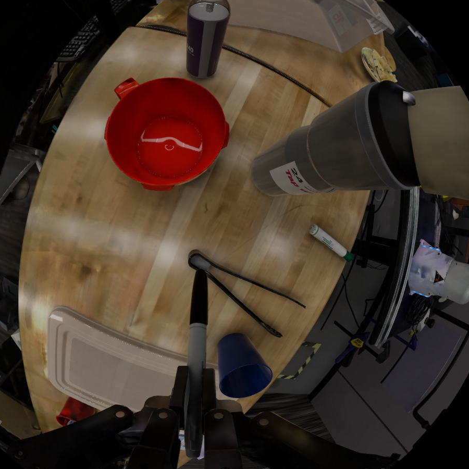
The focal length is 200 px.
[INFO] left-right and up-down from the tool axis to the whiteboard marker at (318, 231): right 19 cm, up 10 cm
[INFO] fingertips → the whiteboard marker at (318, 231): 29 cm
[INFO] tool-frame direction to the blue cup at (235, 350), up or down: down
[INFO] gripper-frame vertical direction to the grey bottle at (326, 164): up
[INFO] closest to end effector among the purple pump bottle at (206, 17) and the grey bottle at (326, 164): the grey bottle
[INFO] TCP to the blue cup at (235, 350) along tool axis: 17 cm
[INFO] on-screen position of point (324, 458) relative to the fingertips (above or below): below
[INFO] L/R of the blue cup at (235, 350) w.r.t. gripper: right
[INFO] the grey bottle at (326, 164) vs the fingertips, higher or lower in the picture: higher
